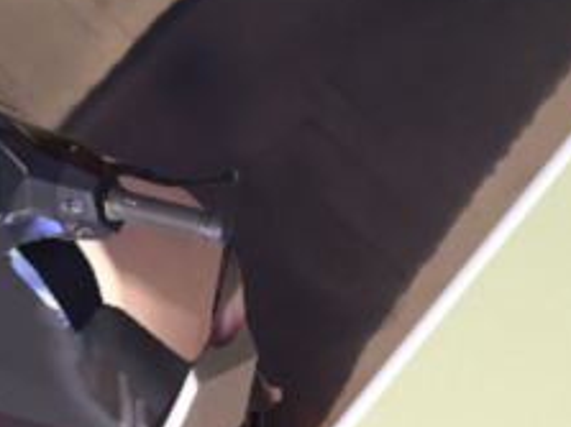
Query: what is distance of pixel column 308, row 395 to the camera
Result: 4.60 m.
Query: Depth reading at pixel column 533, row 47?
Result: 5.02 m.
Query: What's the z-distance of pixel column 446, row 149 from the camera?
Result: 4.88 m.
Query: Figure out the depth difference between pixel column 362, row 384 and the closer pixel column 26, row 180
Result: 1.18 m.
